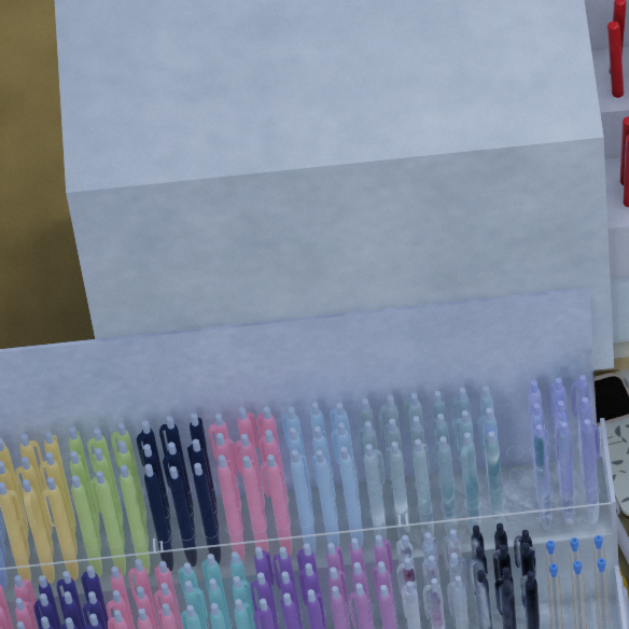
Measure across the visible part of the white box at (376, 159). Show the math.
Actual span ≈ 41.6 cm
Edge pixels: (64, 178), (604, 146)
Span in pixels = sqrt((604 - 64)^2 + (178 - 146)^2) = 541 px
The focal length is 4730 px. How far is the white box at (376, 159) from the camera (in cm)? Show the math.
Distance = focal length * actual span / span in pixels = 4730 * 41.6 / 541 = 363.7 cm
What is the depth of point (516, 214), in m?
3.728
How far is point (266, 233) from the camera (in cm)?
370.9
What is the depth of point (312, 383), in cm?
387.5
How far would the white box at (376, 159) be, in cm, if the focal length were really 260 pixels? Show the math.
Distance = focal length * actual span / span in pixels = 260 * 41.6 / 541 = 20.0 cm
